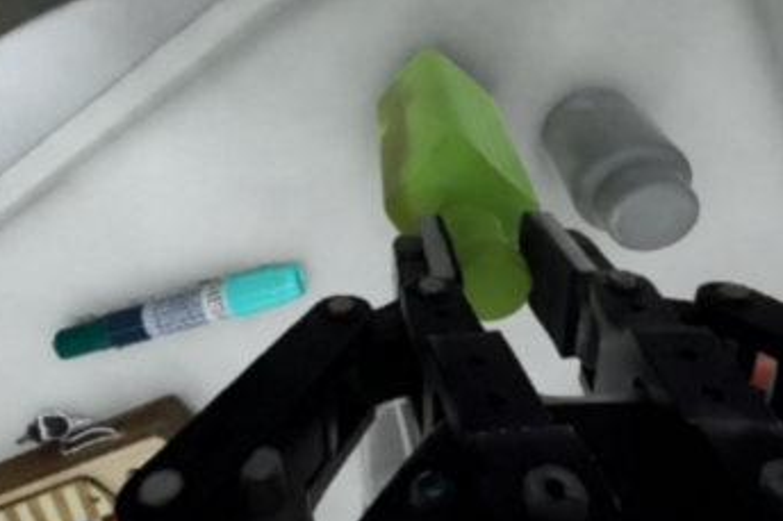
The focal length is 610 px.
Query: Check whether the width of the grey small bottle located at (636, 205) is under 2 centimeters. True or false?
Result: false
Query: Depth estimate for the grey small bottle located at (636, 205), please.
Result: Around 8.2 inches.
